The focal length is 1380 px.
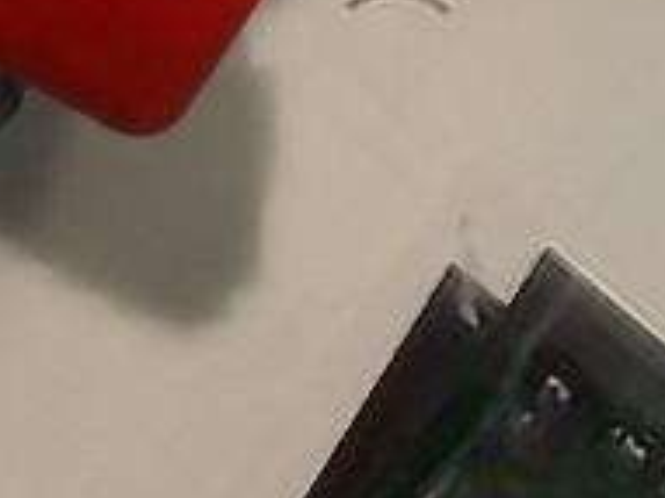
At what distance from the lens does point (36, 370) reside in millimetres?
343

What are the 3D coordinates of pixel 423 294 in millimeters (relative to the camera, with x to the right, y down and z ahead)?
(26, 13, 390)

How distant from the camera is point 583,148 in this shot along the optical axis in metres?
0.425

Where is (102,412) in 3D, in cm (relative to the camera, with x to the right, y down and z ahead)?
(-5.8, 4.1, 34.6)

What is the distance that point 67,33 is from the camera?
0.182 m

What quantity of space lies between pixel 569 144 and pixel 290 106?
9.1cm

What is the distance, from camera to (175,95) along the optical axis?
0.190 metres

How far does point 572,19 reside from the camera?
1.434 feet

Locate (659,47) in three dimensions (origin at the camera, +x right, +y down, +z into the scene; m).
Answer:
(0.105, -0.065, 0.448)

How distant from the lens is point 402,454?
0.374m

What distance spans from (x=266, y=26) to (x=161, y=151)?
0.168ft

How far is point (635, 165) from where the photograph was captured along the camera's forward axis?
0.431 m

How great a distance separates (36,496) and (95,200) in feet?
0.256

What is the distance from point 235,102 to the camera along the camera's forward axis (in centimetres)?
38.4

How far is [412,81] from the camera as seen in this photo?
40.8cm
